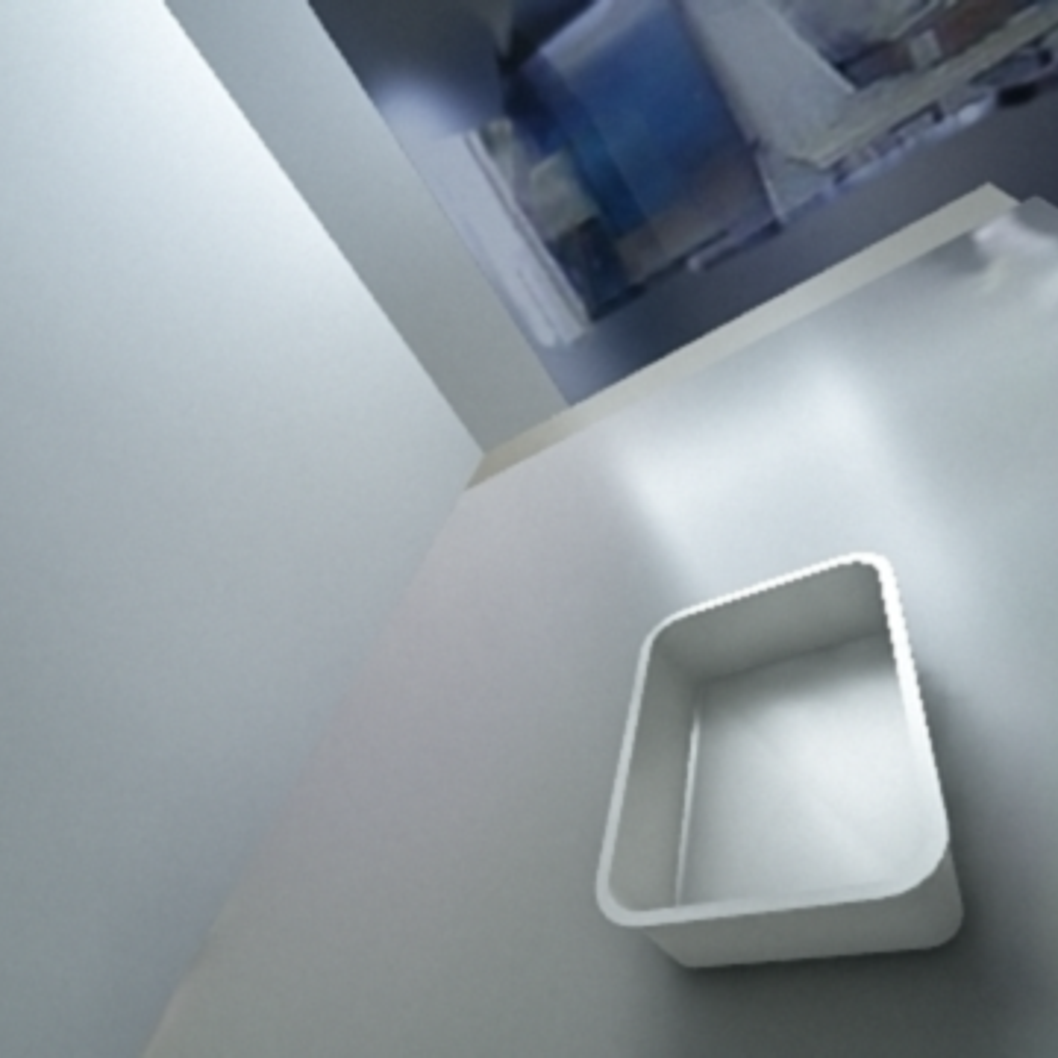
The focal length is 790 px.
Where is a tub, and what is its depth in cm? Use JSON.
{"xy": [821, 750], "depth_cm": 36.6}
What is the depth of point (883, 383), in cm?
62.3
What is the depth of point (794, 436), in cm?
63.9
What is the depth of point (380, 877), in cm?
49.1
